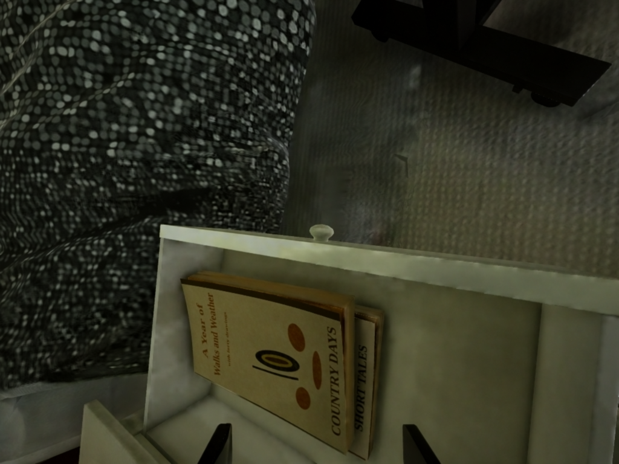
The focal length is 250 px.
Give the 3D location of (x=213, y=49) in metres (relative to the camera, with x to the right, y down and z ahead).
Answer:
(-0.114, -0.218, 0.296)

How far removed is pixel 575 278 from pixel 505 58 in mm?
684

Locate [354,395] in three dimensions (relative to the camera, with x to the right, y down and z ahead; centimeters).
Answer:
(3.4, 12.4, 18.9)

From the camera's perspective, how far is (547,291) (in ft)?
0.317

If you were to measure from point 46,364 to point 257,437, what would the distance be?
0.706 ft

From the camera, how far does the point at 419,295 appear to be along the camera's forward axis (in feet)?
0.606

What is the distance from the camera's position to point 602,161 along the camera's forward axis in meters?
0.537

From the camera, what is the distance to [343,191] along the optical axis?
851mm

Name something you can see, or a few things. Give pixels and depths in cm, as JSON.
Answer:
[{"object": "tan book", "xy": [278, 348], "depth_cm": 19.7}]

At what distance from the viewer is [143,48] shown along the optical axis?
0.275m

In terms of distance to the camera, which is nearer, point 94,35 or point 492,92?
point 94,35

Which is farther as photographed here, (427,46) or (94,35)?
(427,46)

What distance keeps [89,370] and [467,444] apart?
1.105 ft

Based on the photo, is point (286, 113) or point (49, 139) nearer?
point (49, 139)

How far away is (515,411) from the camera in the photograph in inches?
6.06

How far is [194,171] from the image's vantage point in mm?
295

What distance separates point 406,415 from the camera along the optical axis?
18.6 centimetres

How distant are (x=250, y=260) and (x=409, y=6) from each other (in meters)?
0.803
